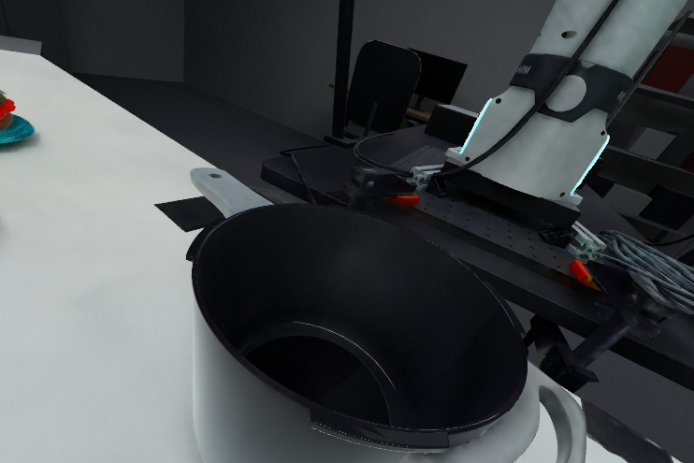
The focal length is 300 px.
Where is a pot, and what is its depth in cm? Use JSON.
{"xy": [315, 408], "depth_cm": 5.9}
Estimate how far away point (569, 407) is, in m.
0.084
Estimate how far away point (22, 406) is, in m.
0.118
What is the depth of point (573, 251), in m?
0.354
